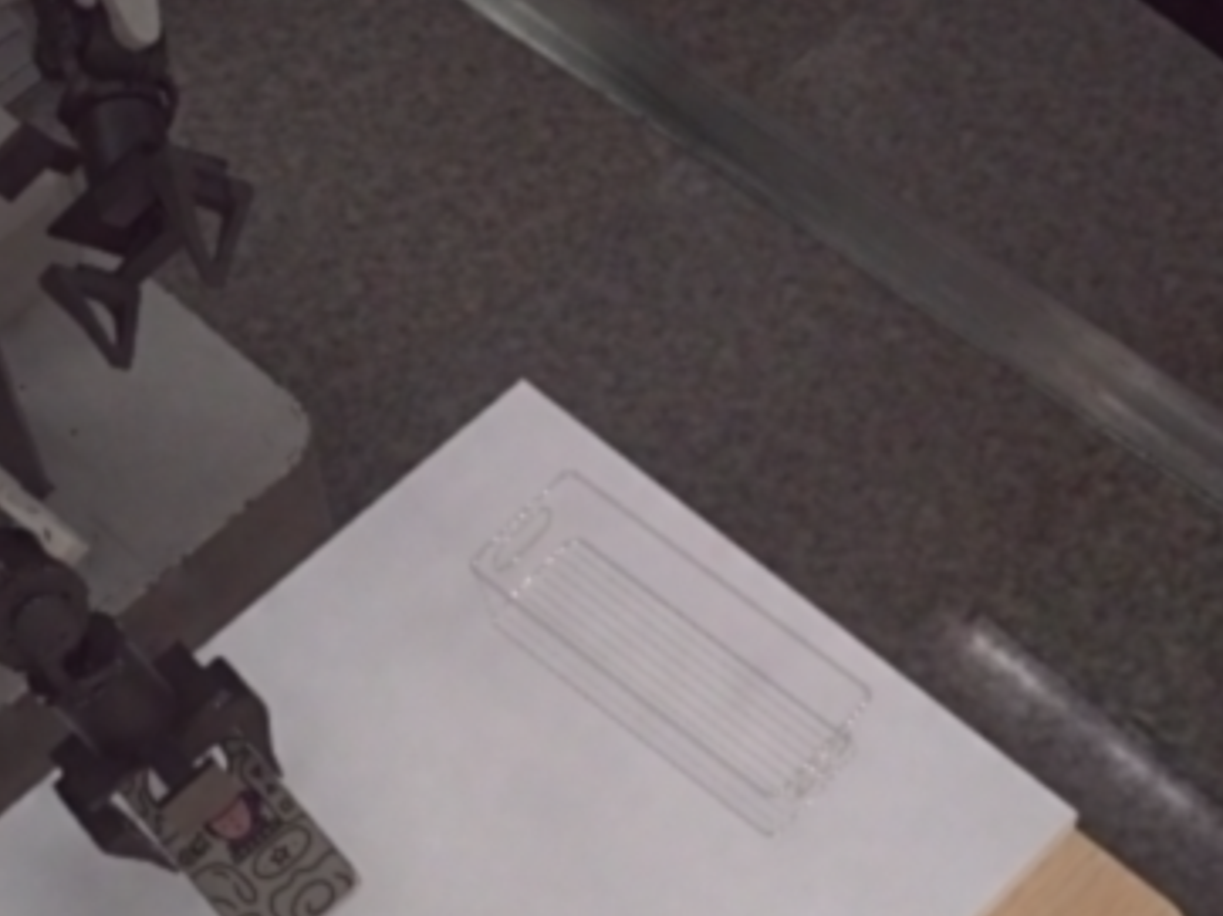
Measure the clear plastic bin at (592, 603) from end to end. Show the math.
Real size ~ 26.3 cm
Opposite edges: (508, 524), (834, 775)
Apparent size = sqrt((834 - 508)**2 + (775 - 524)**2) = 411 px
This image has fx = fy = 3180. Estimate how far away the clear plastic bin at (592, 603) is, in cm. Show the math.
Depth = focal length * real size / apparent size = 3180 * 26.3 / 411 = 203.5 cm
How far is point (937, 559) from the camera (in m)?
2.767
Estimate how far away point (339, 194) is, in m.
3.002
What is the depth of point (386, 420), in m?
2.864
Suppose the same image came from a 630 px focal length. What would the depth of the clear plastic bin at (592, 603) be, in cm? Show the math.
Depth = focal length * real size / apparent size = 630 * 26.3 / 411 = 40.3 cm
